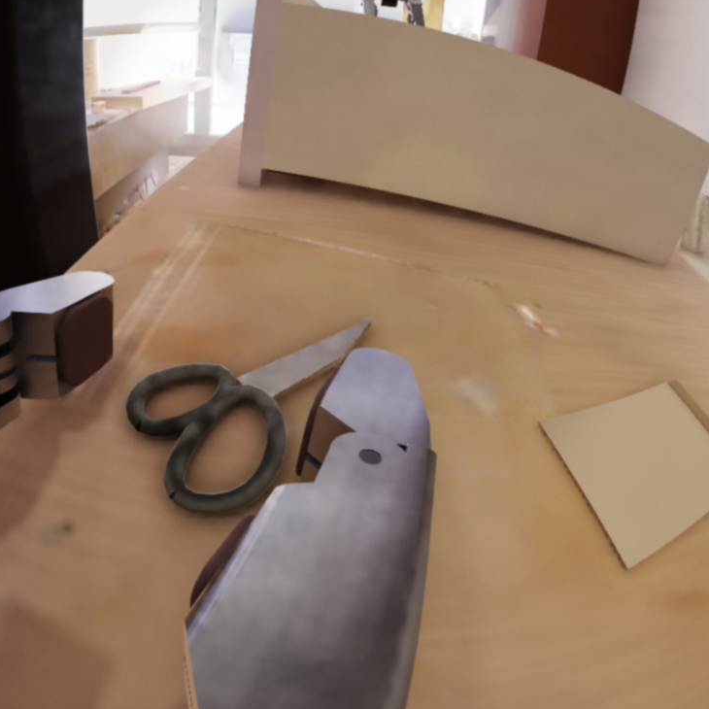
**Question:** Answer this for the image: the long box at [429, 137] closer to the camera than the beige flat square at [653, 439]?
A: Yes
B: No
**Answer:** B

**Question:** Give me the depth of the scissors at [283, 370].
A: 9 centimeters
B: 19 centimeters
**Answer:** B

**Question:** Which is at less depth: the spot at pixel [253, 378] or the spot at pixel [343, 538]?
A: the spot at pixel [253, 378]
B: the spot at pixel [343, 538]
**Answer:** B

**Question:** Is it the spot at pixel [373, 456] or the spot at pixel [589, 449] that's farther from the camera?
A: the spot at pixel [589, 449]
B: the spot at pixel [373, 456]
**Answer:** A

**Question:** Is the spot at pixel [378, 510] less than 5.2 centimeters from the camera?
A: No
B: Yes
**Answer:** A

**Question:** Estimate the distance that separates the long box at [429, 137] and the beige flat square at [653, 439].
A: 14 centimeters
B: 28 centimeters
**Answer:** B

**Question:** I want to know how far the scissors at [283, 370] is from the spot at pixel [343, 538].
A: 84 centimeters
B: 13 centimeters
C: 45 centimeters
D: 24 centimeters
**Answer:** B

